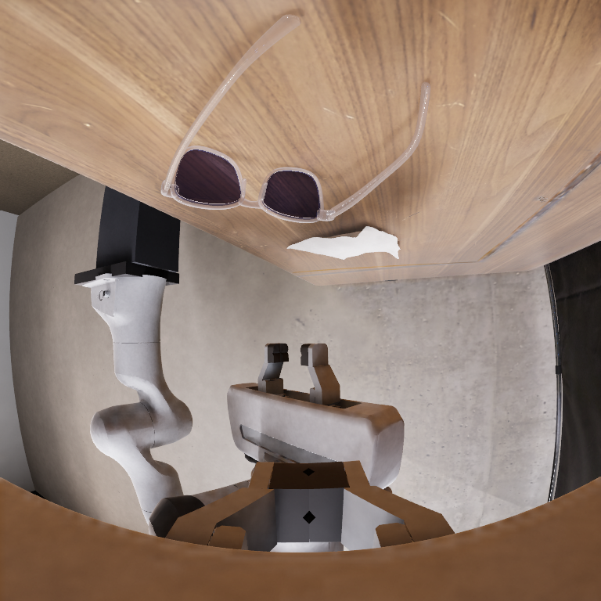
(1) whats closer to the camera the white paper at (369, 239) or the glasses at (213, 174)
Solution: glasses
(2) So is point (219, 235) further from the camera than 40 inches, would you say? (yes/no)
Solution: no
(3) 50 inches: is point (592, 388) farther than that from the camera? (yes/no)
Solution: no
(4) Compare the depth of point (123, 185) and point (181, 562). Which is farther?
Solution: point (123, 185)
